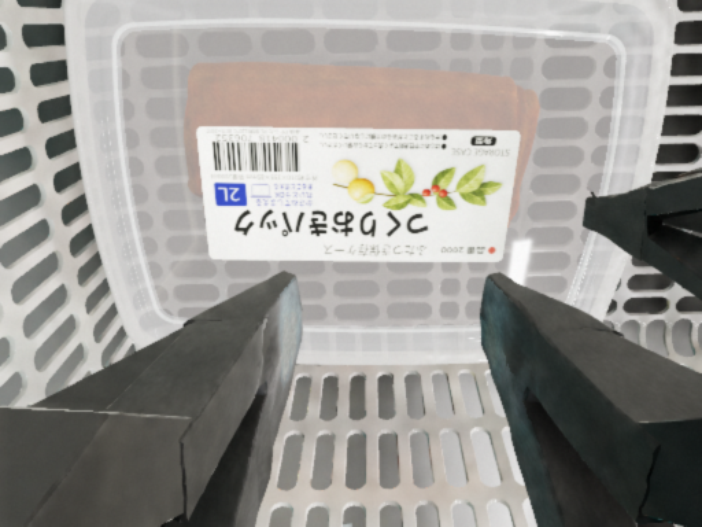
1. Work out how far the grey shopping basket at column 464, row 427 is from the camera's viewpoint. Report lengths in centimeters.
It's 30.4 centimeters away.
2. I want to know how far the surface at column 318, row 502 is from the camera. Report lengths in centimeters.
26.9 centimeters or so.
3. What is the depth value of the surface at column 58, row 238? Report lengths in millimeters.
Roughly 262 millimeters.
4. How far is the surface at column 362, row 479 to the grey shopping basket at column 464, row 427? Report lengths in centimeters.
Just about 13.0 centimeters.
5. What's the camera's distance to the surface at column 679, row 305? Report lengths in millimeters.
Roughly 355 millimeters from the viewpoint.
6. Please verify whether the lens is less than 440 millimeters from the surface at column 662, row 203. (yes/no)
yes
